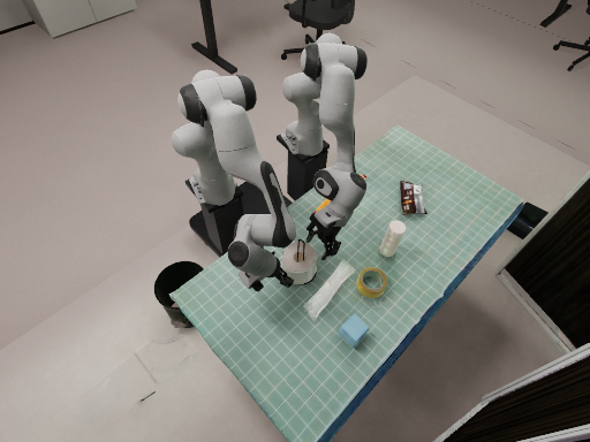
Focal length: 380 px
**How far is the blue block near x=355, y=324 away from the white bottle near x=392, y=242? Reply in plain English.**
They're about 0.34 meters apart.

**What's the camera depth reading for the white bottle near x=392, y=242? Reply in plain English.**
About 1.41 meters from the camera.

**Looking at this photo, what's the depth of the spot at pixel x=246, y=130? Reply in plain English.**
1.00 meters from the camera.

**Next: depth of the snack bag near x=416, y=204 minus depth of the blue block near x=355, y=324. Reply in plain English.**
That's about 0.36 meters.

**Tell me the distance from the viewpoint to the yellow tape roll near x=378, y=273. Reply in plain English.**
The yellow tape roll near x=378, y=273 sits about 1.41 meters away.

